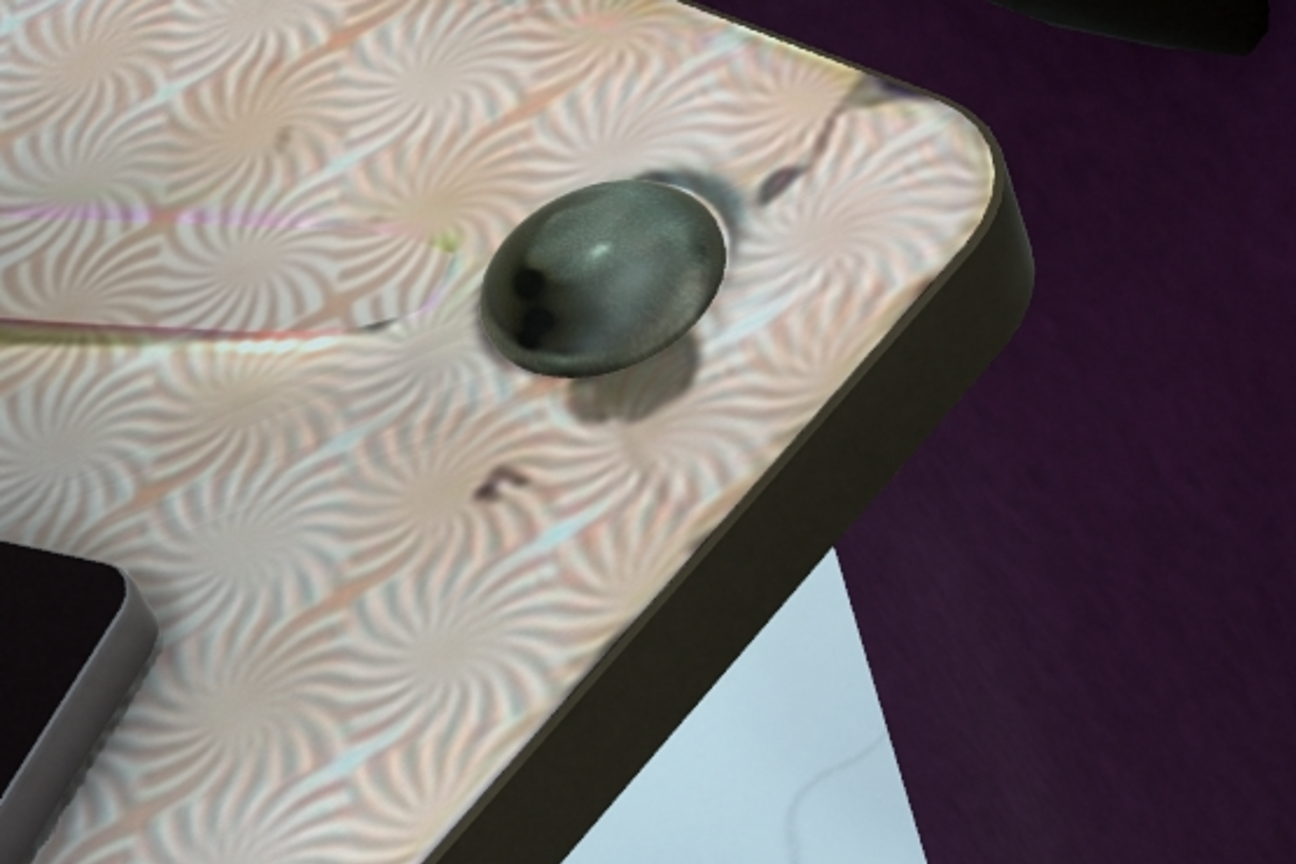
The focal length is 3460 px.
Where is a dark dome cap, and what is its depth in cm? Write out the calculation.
Pixel: (617, 241)
Edge pixels: (487, 336), (716, 221)
Apparent span = √((716 - 487)² + (336 - 221)²) = 256 px
Real span ≈ 3.1 cm
Depth = focal length × real span / apparent span = 3460 × 3.1 / 256 = 41.9 cm
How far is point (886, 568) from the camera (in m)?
0.870
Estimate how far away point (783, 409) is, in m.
0.397
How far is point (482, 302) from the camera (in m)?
0.419
